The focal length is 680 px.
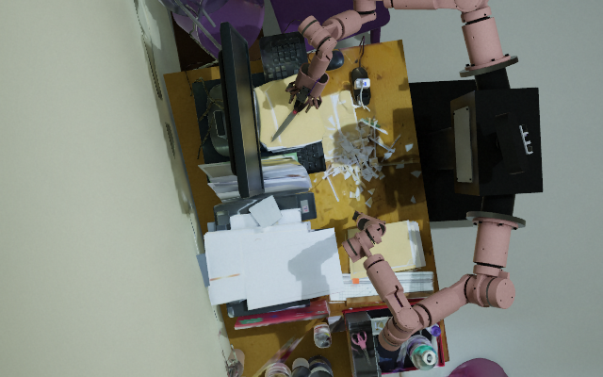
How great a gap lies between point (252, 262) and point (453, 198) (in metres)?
0.999

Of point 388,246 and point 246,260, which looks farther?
point 388,246

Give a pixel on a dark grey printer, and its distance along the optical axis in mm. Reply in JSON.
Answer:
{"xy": [220, 214], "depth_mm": 2160}

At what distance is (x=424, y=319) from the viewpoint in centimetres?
183.7

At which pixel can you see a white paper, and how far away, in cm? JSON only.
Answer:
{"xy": [229, 273], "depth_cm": 215.8}

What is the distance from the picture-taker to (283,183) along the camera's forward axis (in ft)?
6.957

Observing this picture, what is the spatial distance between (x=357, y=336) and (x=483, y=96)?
851mm

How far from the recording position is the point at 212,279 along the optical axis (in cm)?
215.7

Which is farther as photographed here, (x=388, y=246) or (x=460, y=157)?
(x=388, y=246)

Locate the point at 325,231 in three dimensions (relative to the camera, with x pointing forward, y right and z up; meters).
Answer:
(2.162, 0.076, -0.136)

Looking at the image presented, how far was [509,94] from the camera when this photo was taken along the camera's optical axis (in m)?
1.870

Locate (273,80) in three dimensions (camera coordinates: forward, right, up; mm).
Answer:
(2186, -89, 347)

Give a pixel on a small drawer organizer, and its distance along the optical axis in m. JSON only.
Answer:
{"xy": [362, 361], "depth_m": 2.179}

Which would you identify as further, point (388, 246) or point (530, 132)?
point (388, 246)

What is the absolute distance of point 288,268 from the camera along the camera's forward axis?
2.160 metres

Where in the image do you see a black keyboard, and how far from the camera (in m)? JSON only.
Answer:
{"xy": [285, 57], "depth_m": 2.206}

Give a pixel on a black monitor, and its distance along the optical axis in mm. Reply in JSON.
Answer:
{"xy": [238, 74], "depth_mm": 1898}

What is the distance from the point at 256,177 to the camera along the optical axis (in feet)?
6.588

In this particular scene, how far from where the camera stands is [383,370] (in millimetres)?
2344

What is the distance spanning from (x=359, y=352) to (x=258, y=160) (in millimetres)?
693

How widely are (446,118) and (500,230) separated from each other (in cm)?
92.4

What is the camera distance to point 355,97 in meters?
2.304
